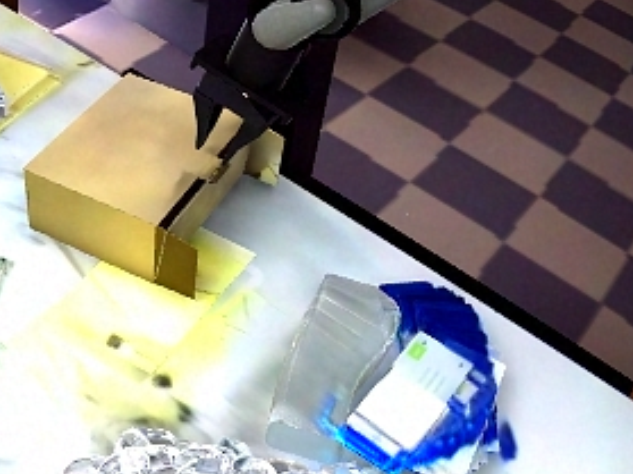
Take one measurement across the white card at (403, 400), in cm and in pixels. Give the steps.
Physical size ≈ 6.7 cm
Endpoints: (379, 382), (435, 423)
Apparent size = sqrt((435 - 379)^2 + (423 - 382)^2) = 69 px
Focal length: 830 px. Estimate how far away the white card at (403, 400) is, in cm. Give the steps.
Distance = focal length * physical size / apparent size = 830 * 6.7 / 69 = 80.6 cm
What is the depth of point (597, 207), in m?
2.216
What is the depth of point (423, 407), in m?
0.773
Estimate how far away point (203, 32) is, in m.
2.312
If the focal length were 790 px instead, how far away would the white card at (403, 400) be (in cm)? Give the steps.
Distance = focal length * physical size / apparent size = 790 * 6.7 / 69 = 76.7 cm
